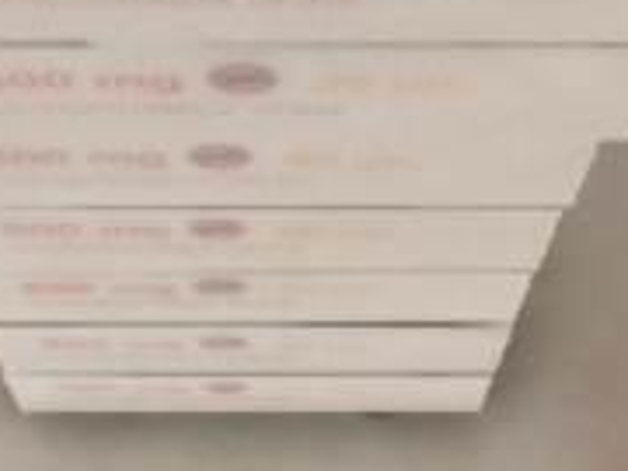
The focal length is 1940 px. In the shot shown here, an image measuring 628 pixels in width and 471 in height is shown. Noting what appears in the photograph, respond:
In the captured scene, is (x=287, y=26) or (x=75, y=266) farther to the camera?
(x=75, y=266)

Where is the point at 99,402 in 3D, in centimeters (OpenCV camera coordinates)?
(-3.2, 2.5, 28.9)

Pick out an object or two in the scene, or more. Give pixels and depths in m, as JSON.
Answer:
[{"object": "white medicine box", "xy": [312, 78], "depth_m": 0.176}]

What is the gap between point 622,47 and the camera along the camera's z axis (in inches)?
6.72

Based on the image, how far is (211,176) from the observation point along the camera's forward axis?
0.20m

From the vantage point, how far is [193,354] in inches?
10.41

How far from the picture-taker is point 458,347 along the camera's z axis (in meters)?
0.26

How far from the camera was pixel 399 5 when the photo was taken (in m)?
0.16

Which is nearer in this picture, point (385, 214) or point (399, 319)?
point (385, 214)

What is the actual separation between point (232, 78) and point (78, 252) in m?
0.06

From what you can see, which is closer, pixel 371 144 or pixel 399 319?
pixel 371 144

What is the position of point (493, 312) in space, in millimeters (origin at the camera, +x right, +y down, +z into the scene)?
(23, 10, 250)

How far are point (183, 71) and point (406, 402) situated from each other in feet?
0.41

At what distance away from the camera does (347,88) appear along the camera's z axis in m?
0.18

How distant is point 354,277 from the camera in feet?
0.77

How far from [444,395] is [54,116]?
11.5 cm

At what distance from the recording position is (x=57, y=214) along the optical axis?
21.3cm

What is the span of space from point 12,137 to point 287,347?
0.08 meters
